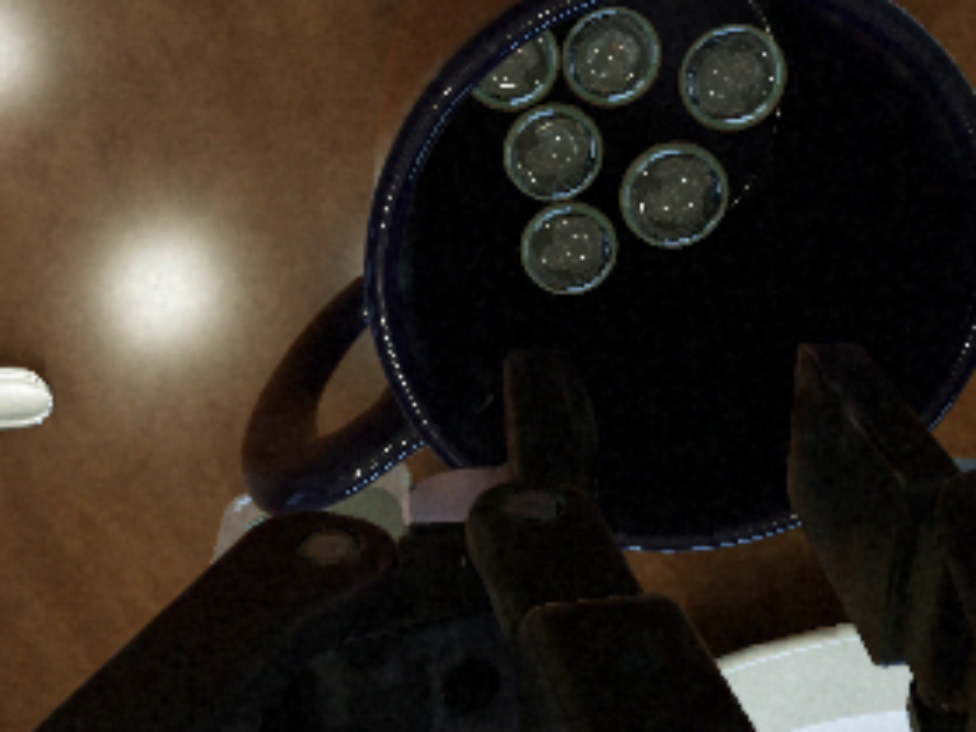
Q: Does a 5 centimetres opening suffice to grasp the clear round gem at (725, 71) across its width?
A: yes
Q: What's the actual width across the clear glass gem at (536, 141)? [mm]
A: 18 millimetres
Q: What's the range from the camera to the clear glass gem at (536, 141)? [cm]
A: 25.3 centimetres
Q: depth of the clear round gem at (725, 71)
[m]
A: 0.248 metres
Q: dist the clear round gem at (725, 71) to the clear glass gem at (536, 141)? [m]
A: 0.035 metres
